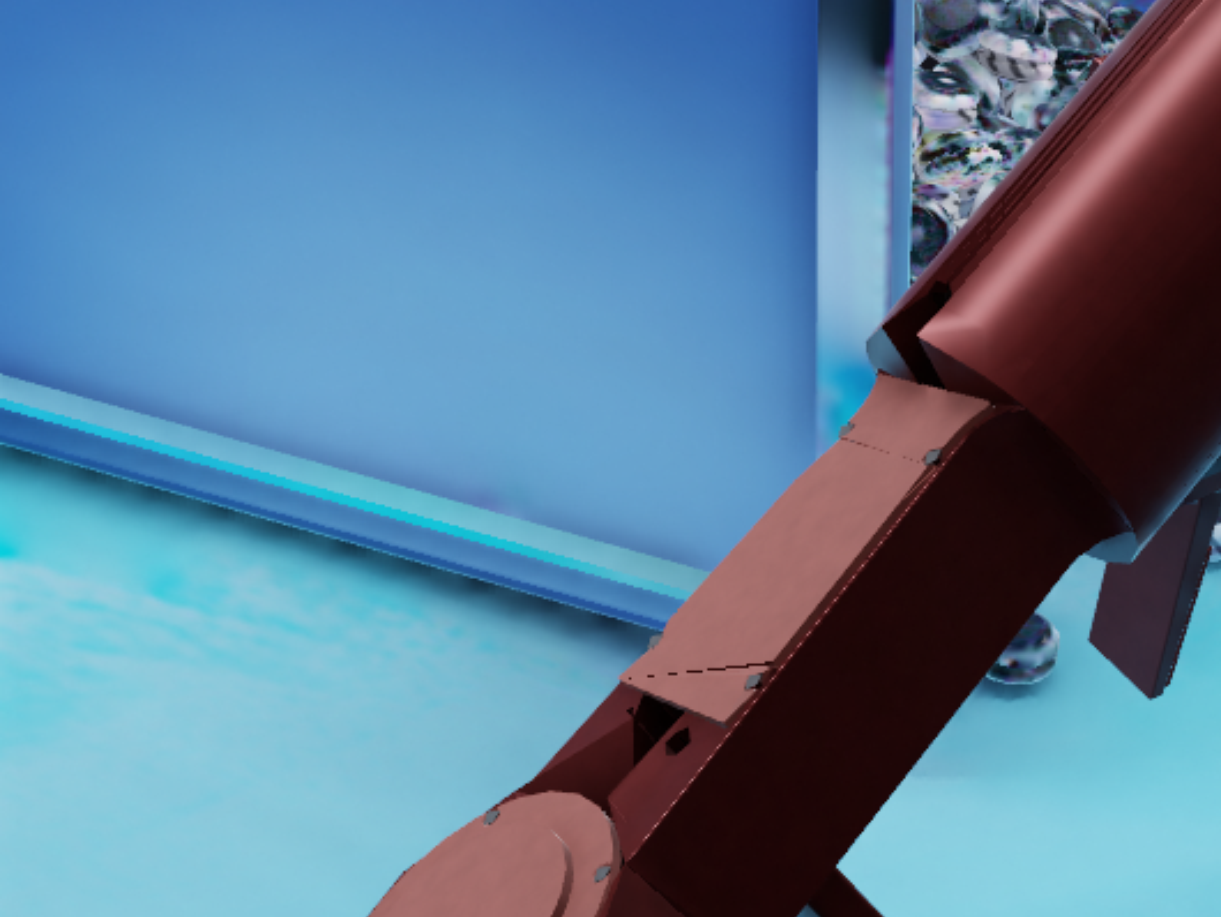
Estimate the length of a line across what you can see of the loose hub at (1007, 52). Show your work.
True size ~ 1.9 cm
Opposite edges: (983, 47), (1048, 63)
Size in the image = sqrt((1048 - 983)**2 + (63 - 47)**2) = 67 px
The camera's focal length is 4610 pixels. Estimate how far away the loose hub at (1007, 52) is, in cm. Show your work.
Depth = focal length * true size / size in the image = 4610 * 1.9 / 67 = 130.7 cm
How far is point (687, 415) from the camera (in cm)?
108.7
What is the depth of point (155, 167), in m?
1.105
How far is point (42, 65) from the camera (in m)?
1.102
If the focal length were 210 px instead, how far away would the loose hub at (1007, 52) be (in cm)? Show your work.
Depth = focal length * true size / size in the image = 210 * 1.9 / 67 = 6.0 cm
